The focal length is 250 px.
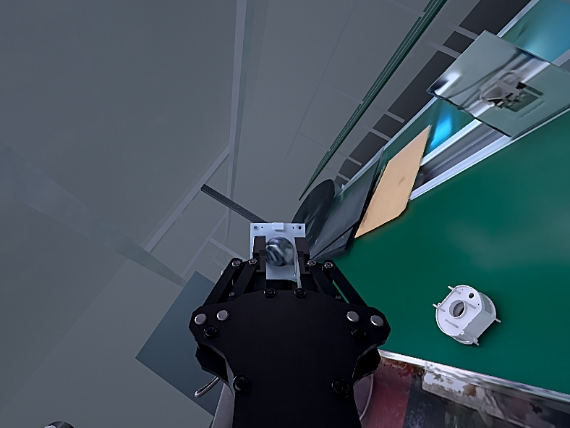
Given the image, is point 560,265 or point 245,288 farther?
point 560,265

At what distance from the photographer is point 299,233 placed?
19.7 centimetres

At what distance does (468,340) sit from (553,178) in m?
0.254

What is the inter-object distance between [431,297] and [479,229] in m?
0.141

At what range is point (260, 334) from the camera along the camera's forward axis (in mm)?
115

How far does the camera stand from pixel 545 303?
0.328 m

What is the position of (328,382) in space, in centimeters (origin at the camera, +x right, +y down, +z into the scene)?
(1.4, 6.1, 10.2)

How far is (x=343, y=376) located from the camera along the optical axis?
0.343 feet

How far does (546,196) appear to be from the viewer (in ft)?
1.283

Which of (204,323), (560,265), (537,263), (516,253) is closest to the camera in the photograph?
(204,323)

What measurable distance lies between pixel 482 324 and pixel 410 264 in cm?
24.0

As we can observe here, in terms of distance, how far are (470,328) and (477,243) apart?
0.157m

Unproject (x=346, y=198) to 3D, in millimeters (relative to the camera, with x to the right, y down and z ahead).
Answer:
(305, -89, 1349)

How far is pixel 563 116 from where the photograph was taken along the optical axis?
433 mm

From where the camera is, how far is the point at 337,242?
1103mm

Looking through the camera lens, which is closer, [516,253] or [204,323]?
[204,323]

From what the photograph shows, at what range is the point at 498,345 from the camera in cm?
34.9

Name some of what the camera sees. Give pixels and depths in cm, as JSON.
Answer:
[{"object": "dark gray board", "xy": [349, 206], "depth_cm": 121.1}]
